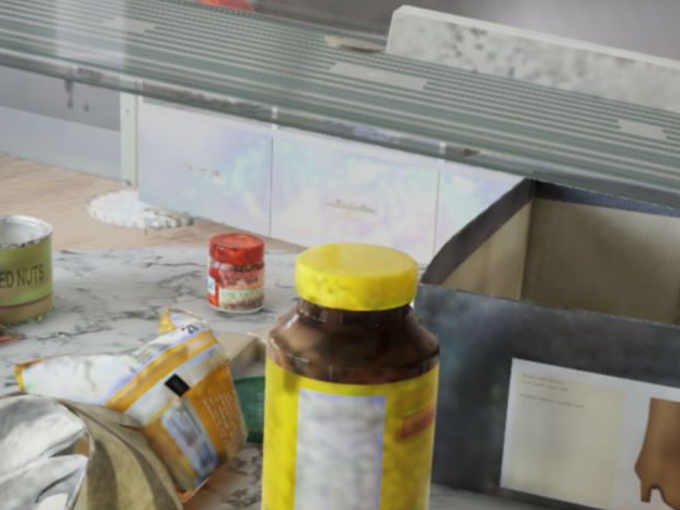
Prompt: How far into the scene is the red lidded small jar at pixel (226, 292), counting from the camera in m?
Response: 0.919

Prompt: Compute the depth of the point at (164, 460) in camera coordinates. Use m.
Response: 0.622

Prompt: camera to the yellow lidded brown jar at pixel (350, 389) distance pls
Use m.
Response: 0.516

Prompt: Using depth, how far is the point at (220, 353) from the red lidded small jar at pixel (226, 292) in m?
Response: 0.265

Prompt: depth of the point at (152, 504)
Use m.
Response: 0.576

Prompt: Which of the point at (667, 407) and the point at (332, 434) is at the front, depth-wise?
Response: point at (332, 434)

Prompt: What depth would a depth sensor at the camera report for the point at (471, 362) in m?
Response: 0.646

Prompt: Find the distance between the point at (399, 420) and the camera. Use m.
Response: 0.527

